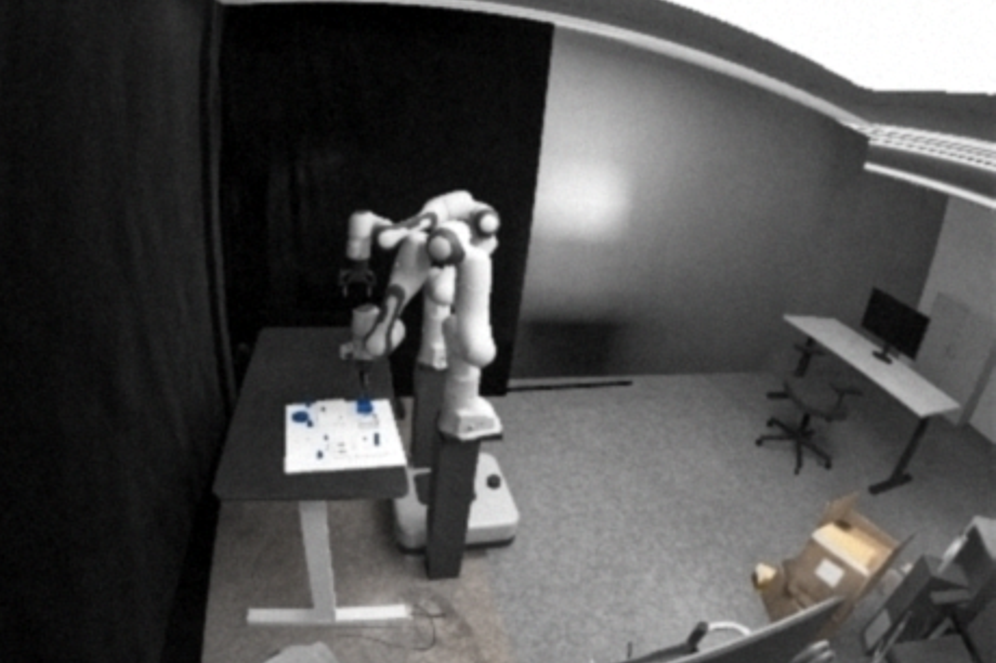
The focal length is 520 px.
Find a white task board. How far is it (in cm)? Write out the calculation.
Location: (351, 445)
Endpoints: (286, 438), (395, 431)
Span in the image = sqrt((395 - 286)**2 + (438 - 431)**2) = 109 px
True span ~ 37.5 cm
Distance from the camera = focal length * true span / span in the image = 520 * 37.5 / 109 = 178.9 cm
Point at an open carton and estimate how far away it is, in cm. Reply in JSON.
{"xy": [836, 531], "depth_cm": 161.9}
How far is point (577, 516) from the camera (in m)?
2.540
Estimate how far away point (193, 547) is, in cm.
209.7
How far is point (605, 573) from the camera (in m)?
2.205
